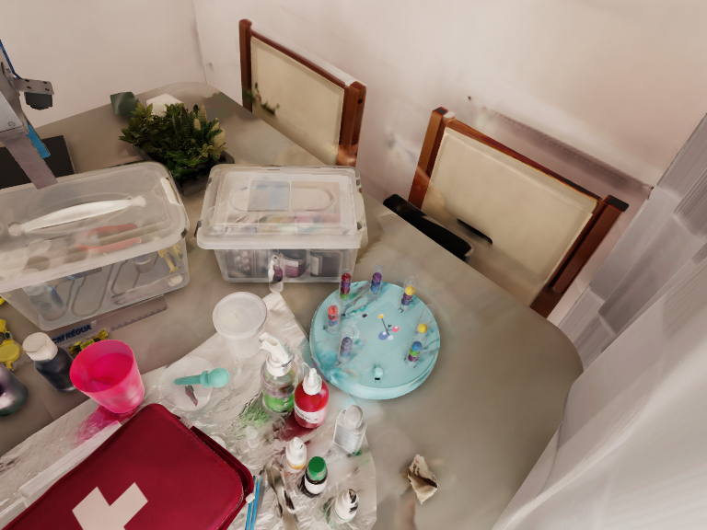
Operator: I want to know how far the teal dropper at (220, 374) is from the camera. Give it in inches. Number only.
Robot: 21.0
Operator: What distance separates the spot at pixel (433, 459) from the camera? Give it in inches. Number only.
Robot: 21.6
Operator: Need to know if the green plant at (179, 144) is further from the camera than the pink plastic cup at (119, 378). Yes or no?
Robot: Yes.
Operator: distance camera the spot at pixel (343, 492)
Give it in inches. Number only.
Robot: 18.2
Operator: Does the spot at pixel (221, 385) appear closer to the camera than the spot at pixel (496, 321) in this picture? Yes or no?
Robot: Yes.
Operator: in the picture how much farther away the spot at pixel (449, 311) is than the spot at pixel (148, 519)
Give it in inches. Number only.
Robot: 11.8
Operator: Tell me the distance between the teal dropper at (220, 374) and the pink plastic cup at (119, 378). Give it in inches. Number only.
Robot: 4.5
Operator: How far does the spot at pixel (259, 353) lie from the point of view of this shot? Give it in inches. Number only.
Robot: 24.4
